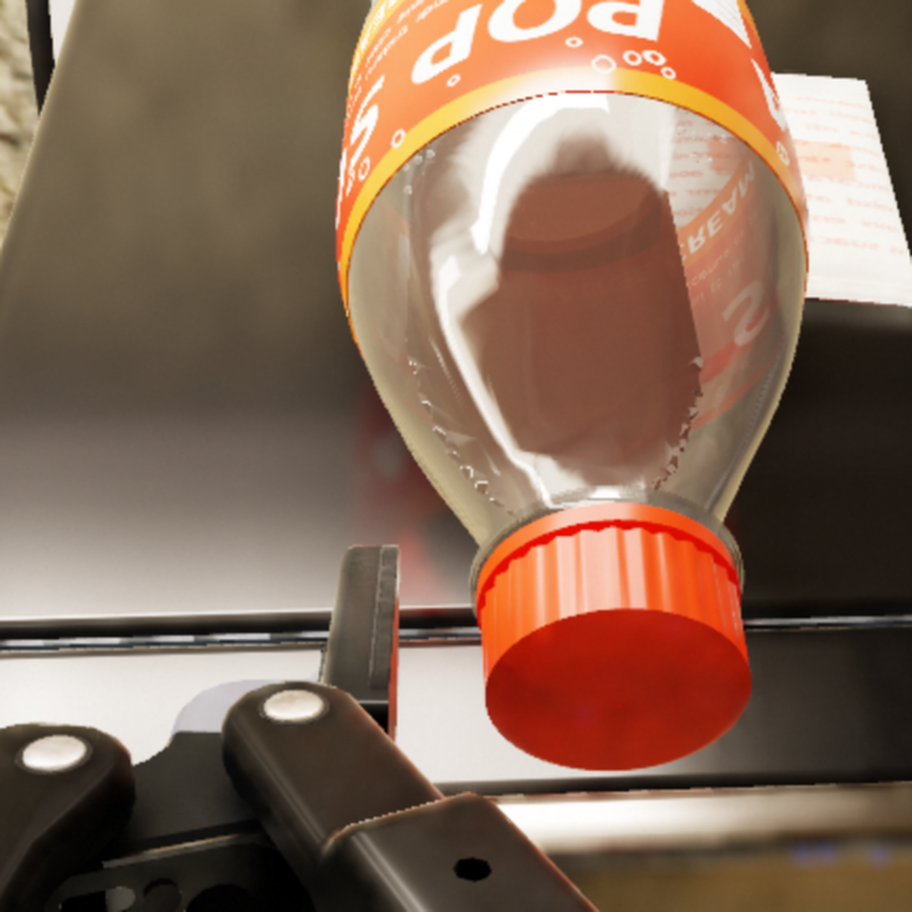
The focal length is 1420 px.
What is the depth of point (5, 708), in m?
0.205
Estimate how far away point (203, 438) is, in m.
0.245
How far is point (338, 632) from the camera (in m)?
0.137
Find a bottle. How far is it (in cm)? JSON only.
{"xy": [594, 277], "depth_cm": 17.8}
